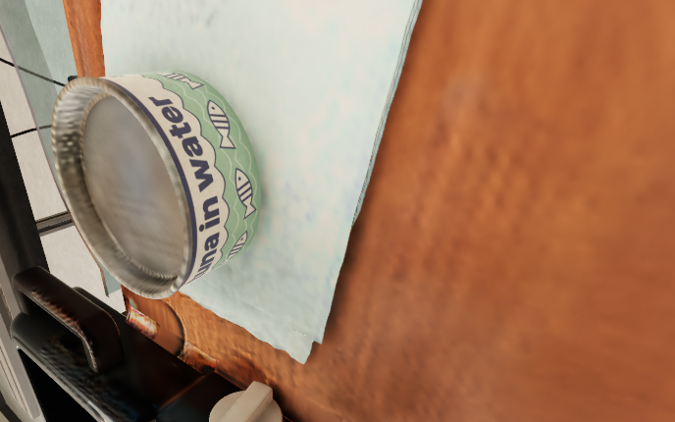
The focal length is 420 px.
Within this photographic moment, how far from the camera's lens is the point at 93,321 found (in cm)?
17.1

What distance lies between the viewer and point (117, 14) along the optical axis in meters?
0.136

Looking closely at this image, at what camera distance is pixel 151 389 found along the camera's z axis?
167 millimetres

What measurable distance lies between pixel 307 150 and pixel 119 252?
79 millimetres

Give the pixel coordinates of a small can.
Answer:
(179, 170)

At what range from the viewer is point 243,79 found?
11.8 cm

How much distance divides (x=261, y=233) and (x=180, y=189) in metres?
0.037

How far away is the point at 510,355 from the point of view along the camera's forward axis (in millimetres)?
106

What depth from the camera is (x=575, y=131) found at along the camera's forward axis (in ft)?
0.289

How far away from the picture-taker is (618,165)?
8.6 cm

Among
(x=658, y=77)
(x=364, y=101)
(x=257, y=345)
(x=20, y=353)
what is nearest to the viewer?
(x=658, y=77)

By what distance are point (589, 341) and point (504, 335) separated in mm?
16

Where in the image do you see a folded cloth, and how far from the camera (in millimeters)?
(276,67), 111 millimeters

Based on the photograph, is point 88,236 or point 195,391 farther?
point 195,391

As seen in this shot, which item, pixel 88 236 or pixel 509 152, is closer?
pixel 509 152

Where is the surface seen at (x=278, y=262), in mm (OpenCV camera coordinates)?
(-21, 17, 131)

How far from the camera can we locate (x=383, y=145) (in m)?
0.108

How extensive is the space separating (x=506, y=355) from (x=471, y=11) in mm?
75

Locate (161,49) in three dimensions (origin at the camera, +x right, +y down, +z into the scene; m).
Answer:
(-0.055, -0.048, 0.130)
